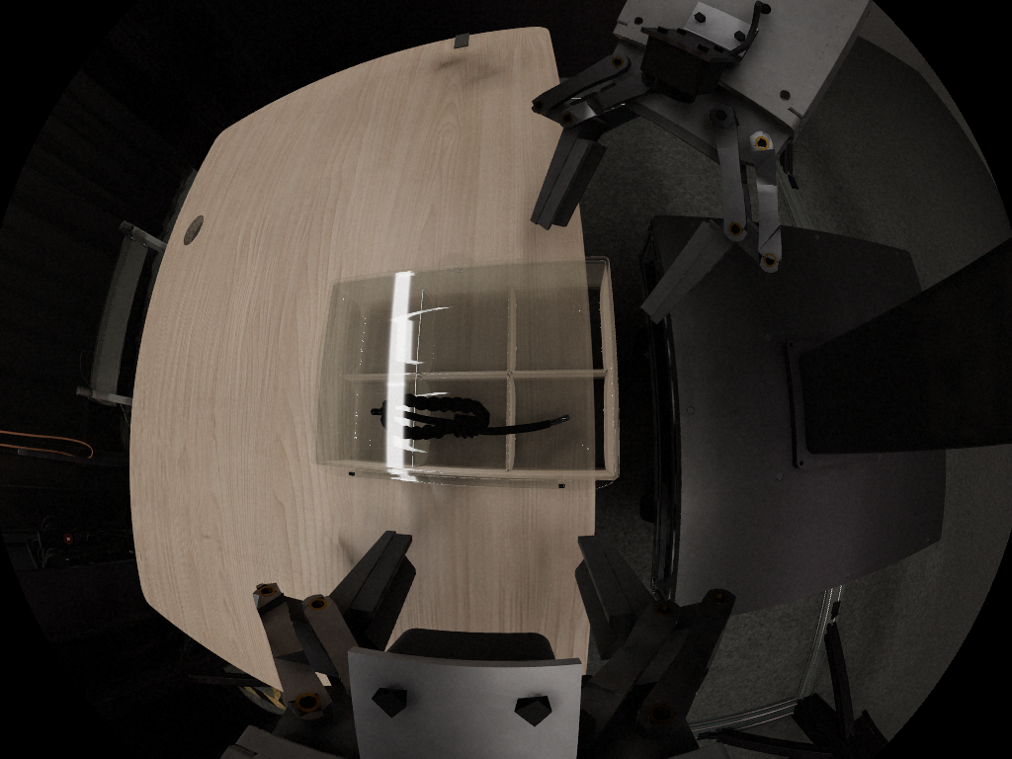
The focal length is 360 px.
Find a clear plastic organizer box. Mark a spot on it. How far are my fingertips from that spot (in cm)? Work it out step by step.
Where the fingertips would meet: pixel (495, 546), depth ≈ 15.7 cm
Clear plastic organizer box: pixel (513, 368), depth ≈ 18.8 cm
Ahead = object depth − fingertip depth = 18.8 − 15.7 = 3.1 cm
Right of the fingertips ≈ 0.9 cm
Down from the fingertips ≈ -8.4 cm
Total distance = √(ahead² + right² + down²) = √(3.1² + 0.9² + (-8.4)²) = 9.0 cm
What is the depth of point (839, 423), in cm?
29.1
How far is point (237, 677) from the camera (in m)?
0.68
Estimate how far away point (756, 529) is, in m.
0.36
